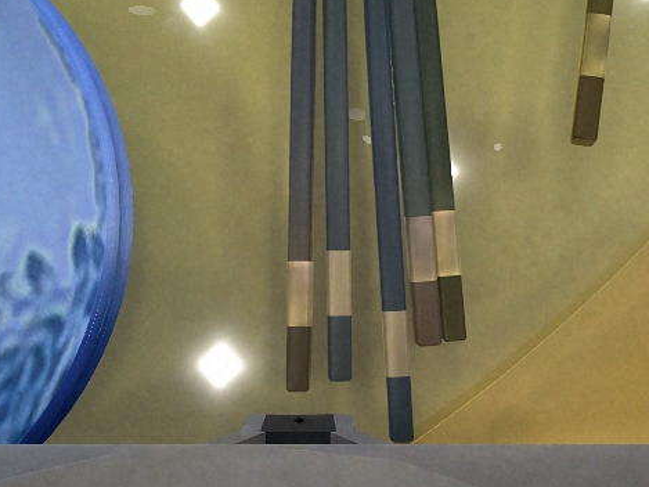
the chopstick near column 343, row 271 camera range	5.8 in
the spot at pixel column 51, row 273 range from camera	5.3 in
foreground pick, the spot at pixel column 86, row 165 vs the spot at pixel column 336, row 92	the spot at pixel column 86, row 165
closer: the spot at pixel column 403, row 455 or the spot at pixel column 15, row 151	the spot at pixel column 403, row 455
